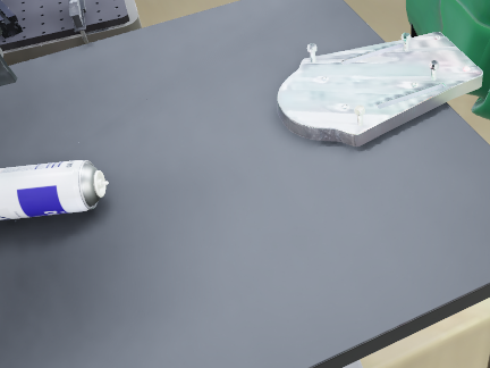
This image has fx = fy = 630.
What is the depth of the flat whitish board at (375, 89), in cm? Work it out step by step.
Actual size ≈ 27.8 cm
Edge pixels: (278, 101), (481, 78)
Apparent size = √((481 − 278)² + (101 − 78)²) = 204 px
Distance = focal length × actual size ÷ apparent size = 630 × 27.8 ÷ 204 = 85.9 cm
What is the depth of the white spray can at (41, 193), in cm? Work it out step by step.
Actual size ≈ 5.8 cm
Edge pixels: (39, 164), (44, 215)
Apparent size = √((44 − 39)² + (215 − 164)²) = 51 px
Distance = focal length × actual size ÷ apparent size = 630 × 5.8 ÷ 51 = 71.6 cm
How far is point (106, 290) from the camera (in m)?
0.66
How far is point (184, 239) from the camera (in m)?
0.71
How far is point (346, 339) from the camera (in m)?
0.61
